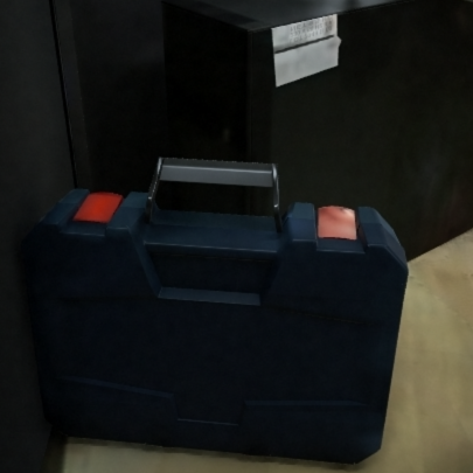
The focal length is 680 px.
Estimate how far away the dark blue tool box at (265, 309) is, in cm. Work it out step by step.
Real span ≈ 36.8 cm
Edges: (25, 285), (400, 323)
Span in the image = √((400 − 25)² + (323 − 285)²) = 377 px
Distance from the camera = focal length × real span ÷ span in the image = 680 × 36.8 ÷ 377 = 66.4 cm
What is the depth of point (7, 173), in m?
0.638
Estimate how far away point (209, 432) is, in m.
0.743
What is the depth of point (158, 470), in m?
0.746
